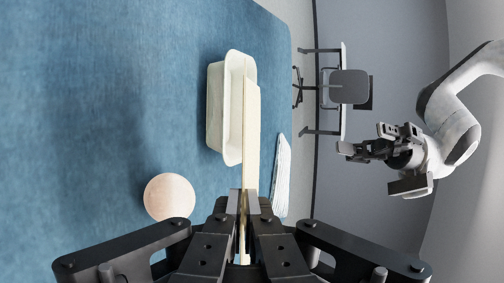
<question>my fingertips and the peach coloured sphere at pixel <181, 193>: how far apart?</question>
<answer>16.0 centimetres</answer>
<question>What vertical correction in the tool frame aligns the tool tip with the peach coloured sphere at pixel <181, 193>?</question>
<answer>down by 4.7 centimetres</answer>
